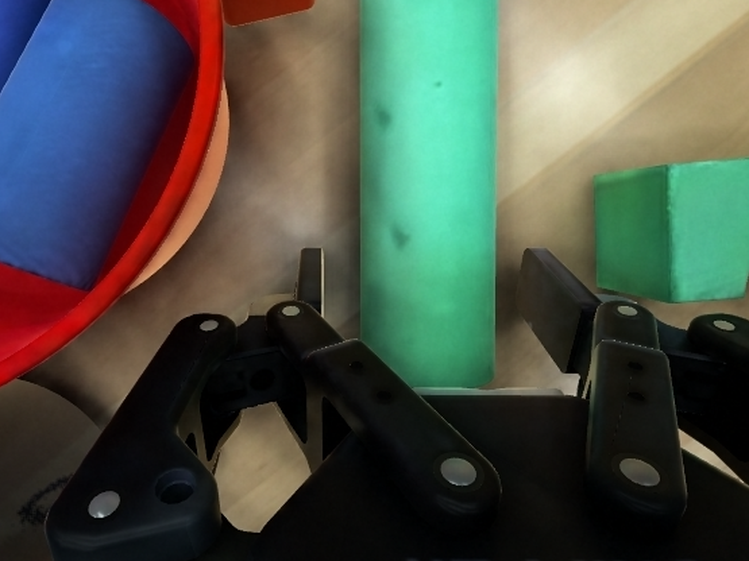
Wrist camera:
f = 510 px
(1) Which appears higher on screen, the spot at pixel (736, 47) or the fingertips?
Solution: The spot at pixel (736, 47)
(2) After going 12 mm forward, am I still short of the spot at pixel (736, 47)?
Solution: Yes
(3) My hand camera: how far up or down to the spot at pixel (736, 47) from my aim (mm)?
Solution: 66 mm up
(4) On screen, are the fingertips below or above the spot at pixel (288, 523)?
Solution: Above
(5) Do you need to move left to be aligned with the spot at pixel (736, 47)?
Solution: No
